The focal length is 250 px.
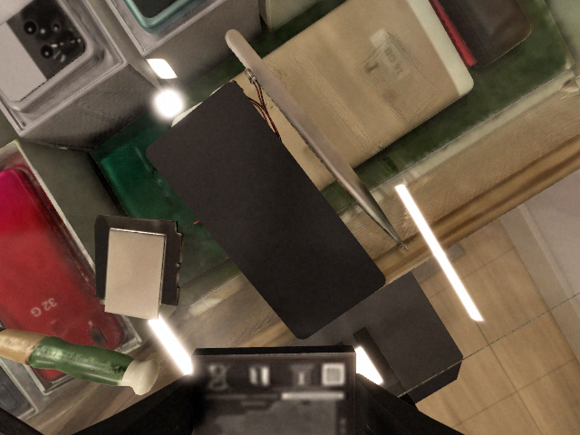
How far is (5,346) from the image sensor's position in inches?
4.44

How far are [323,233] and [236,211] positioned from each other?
0.132 ft

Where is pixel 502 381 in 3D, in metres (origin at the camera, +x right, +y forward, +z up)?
(0.964, 1.173, -0.748)

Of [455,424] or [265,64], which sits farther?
[455,424]

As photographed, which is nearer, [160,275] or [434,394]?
[160,275]

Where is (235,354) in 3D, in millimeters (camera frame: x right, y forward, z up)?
(-18, 79, -44)

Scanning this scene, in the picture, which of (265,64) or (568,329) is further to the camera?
(568,329)

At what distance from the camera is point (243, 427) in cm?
8.0

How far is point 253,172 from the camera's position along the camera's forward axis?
0.354 feet

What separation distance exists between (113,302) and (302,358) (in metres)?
0.10

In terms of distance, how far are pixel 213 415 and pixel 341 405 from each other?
1.63 inches

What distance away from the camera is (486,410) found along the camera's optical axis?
1183mm

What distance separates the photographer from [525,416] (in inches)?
46.96

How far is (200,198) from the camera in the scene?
0.11 metres

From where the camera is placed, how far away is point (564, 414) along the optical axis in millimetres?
1199

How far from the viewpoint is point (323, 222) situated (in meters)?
0.11

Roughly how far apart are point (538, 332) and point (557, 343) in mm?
107
